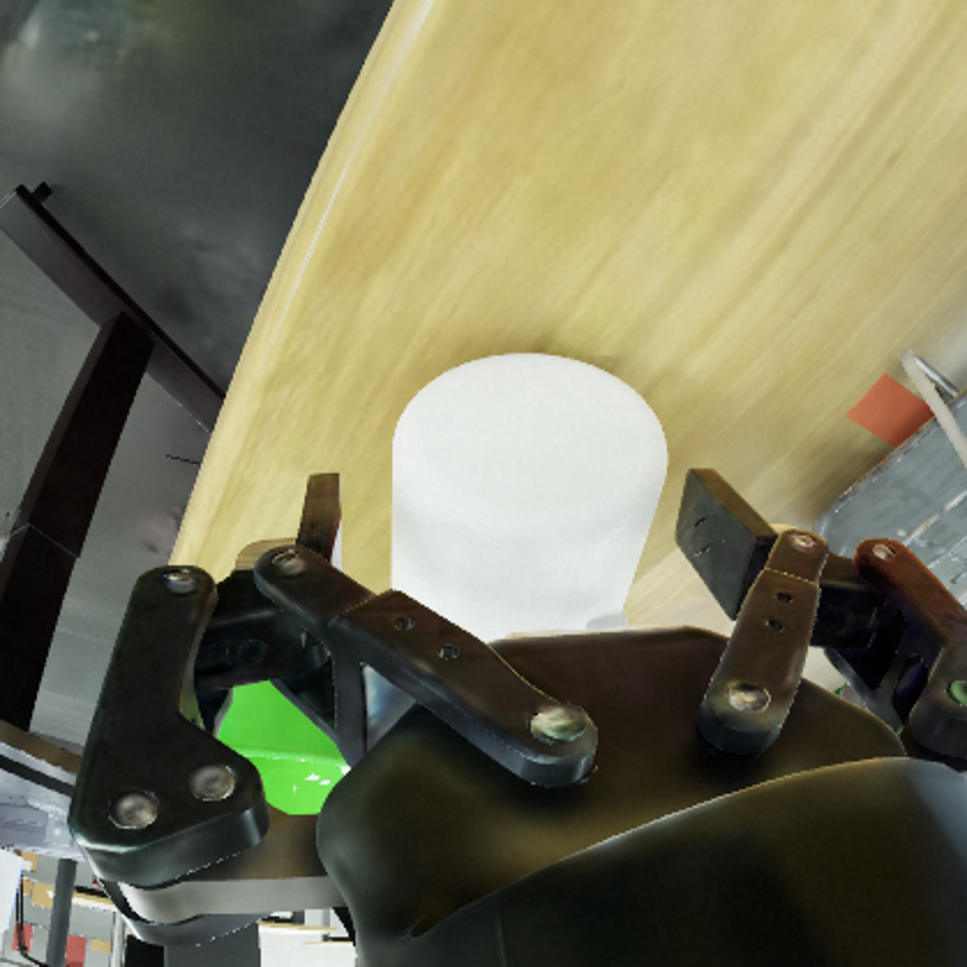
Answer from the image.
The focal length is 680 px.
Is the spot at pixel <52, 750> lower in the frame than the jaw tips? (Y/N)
Y.
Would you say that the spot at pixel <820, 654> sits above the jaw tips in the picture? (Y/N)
N.
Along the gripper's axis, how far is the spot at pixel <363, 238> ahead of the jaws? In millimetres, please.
Around 6 millimetres.
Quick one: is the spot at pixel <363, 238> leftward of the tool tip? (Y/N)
Y.
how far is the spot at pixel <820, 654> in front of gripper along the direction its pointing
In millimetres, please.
Around 105 millimetres.
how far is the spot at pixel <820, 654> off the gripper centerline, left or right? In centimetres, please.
Right: 23.5 centimetres.
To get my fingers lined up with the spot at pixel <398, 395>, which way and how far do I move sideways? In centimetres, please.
Left: 2.9 centimetres.
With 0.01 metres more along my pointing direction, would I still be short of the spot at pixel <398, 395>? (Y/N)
Y.
